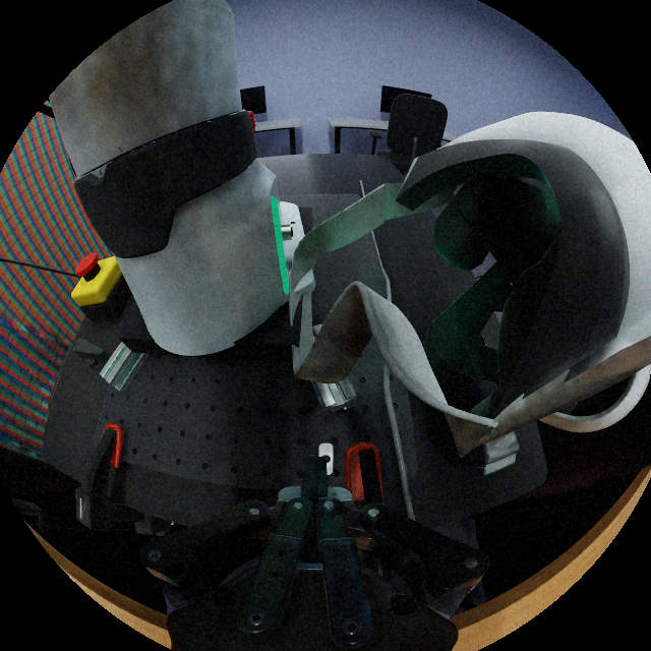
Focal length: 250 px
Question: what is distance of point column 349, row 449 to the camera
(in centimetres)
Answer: Approx. 16.2 centimetres.

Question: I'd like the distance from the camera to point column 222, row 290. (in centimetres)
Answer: Approx. 14.4 centimetres.

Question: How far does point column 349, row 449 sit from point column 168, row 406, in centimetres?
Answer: Approx. 16.3 centimetres.

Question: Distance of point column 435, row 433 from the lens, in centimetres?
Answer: Approx. 18.3 centimetres.

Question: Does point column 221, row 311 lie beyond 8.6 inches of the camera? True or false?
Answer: False.

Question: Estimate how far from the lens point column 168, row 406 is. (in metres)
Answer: Approx. 0.186 metres.

